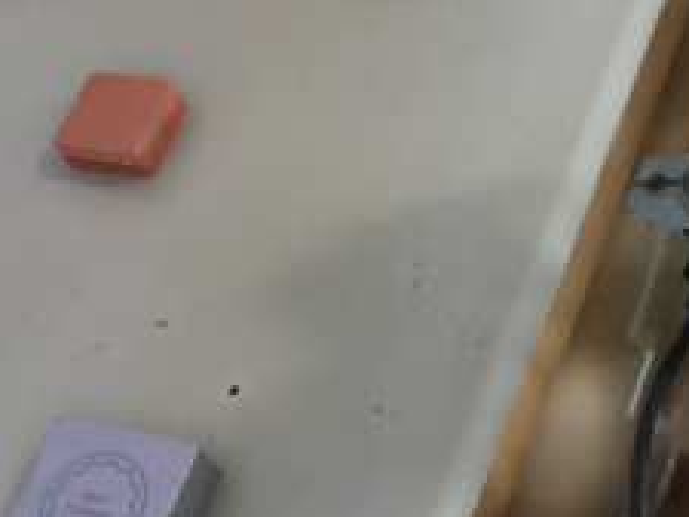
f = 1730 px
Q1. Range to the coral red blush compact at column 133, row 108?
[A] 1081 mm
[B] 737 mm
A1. [B] 737 mm

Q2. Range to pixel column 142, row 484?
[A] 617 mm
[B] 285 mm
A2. [A] 617 mm

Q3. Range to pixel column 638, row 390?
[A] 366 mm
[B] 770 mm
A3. [B] 770 mm

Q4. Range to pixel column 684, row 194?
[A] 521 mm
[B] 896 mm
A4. [A] 521 mm

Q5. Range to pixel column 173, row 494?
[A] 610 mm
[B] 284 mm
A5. [A] 610 mm

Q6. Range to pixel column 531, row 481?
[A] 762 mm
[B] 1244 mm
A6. [A] 762 mm

